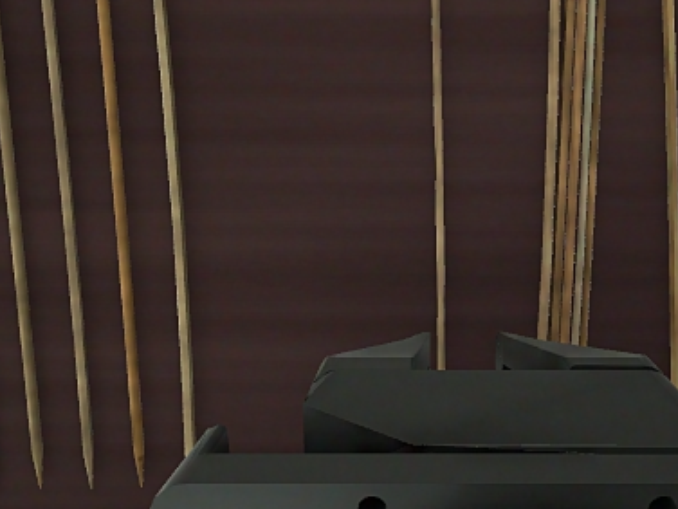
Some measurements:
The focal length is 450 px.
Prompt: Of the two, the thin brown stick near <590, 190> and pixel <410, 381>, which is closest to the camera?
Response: pixel <410, 381>

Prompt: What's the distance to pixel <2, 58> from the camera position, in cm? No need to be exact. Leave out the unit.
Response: 20

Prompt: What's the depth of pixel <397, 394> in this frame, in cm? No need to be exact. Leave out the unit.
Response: 8

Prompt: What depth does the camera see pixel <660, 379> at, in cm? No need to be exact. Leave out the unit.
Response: 7

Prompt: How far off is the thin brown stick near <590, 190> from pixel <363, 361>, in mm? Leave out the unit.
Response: 124

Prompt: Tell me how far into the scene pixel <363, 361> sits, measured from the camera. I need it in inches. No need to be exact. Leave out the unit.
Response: 4

